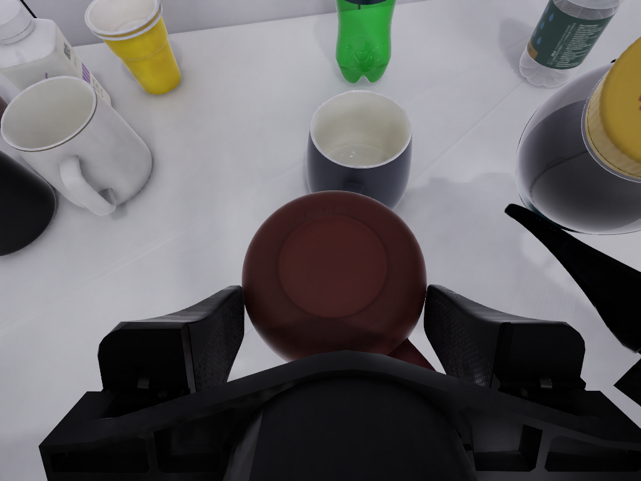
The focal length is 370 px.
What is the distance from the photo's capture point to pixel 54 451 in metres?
0.086

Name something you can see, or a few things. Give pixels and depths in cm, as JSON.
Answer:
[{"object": "green soda bottle", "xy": [355, 51], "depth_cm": 37.6}, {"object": "clear water bottle", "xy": [568, 36], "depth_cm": 34.6}, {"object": "white mug", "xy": [106, 158], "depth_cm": 32.5}]

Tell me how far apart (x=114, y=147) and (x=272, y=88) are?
0.618ft

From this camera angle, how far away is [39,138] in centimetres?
34.8

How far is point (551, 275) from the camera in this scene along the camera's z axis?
1.027 feet

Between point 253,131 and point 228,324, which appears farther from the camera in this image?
point 253,131

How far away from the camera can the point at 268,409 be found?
0.260 ft

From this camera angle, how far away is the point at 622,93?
73mm

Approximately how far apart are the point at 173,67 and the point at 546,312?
45.4cm

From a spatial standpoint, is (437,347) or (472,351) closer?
(472,351)

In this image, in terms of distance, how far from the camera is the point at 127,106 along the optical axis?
0.430 metres

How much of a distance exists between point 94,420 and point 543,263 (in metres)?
0.338

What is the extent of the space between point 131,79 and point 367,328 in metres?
0.455

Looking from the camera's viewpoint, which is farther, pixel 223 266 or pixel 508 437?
pixel 223 266

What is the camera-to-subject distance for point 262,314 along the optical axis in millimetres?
160

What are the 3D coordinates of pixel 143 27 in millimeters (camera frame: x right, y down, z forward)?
(-174, -209, 359)

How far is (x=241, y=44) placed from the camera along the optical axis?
465 mm

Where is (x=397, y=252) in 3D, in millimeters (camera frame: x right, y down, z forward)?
(35, 6, 166)
